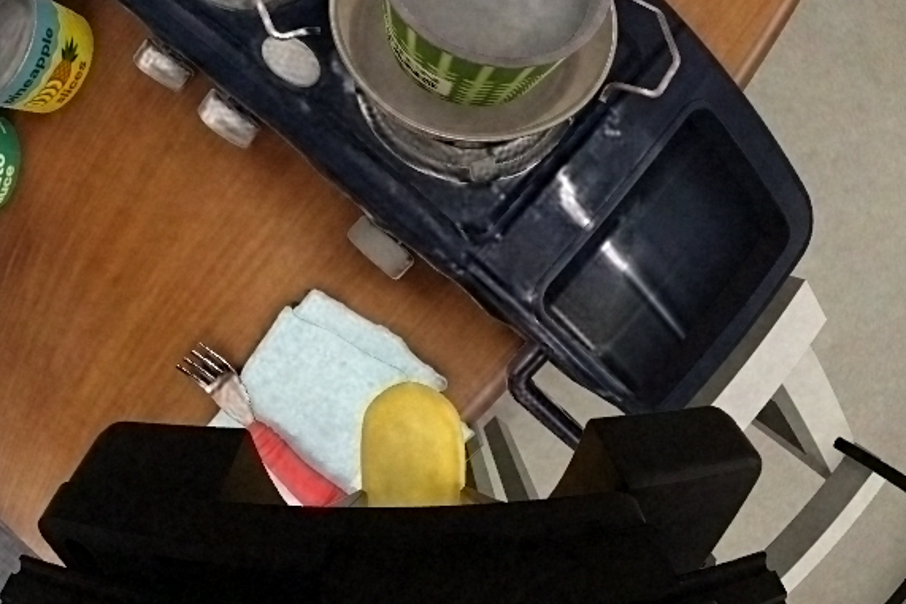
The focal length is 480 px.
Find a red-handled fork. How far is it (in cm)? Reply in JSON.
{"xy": [294, 481], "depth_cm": 22.7}
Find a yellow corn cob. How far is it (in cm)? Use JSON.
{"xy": [408, 425], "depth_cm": 13.1}
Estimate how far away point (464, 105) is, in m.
0.16
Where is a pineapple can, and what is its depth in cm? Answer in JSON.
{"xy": [42, 83], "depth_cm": 17.4}
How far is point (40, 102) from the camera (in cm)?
18.7
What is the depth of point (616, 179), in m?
0.17
